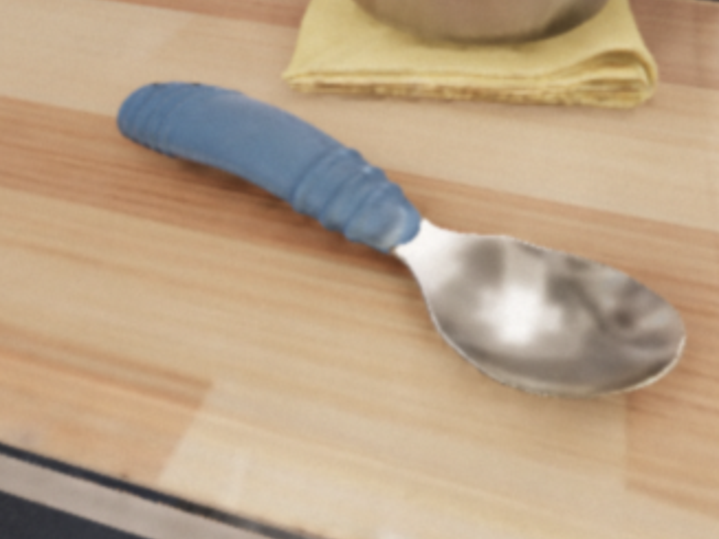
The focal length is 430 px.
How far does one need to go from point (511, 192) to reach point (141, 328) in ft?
0.27

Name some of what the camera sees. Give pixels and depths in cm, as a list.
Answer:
- blue handled spoon (579, 342): 6.8 cm
- yellow cloth (388, 67): 12.1 cm

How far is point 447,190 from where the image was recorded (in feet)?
0.33

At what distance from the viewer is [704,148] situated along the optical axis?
0.10 meters

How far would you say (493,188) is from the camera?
99 millimetres

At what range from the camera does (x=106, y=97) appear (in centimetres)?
13.9

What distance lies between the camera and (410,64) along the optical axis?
0.12m

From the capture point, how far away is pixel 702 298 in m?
0.07

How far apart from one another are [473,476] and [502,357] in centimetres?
2.0

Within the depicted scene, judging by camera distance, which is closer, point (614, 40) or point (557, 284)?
point (557, 284)

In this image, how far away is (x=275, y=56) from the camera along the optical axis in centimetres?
14.7

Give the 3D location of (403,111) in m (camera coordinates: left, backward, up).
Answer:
(-0.014, -0.122, 0.043)

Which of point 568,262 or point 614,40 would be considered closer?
point 568,262

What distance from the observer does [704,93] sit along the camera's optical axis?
4.47 inches

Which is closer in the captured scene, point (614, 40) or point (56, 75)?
point (614, 40)

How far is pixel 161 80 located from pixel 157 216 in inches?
2.29

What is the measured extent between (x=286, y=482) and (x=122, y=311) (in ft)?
0.16

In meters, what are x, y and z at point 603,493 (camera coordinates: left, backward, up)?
(-0.037, -0.056, -0.034)
